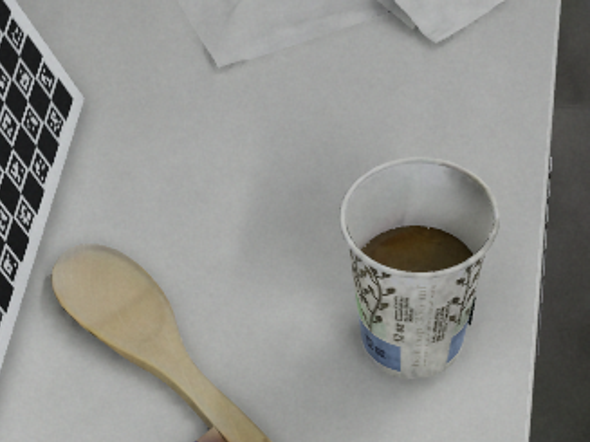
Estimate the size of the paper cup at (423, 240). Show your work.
Physical size ≈ 13.1 cm
Endpoints: (407, 157), (448, 367)
Size in pixels = √((448 − 407)² + (367 − 157)²) = 214 px
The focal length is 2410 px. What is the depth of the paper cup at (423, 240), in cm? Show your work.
Distance from the camera = focal length × physical size / size in pixels = 2410 × 13.1 / 214 = 147.5 cm
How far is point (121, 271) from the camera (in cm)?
149.9
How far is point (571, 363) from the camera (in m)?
2.483
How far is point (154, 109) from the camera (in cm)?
159.0
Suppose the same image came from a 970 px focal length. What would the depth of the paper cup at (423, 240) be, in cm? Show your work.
Distance from the camera = focal length × physical size / size in pixels = 970 × 13.1 / 214 = 59.4 cm
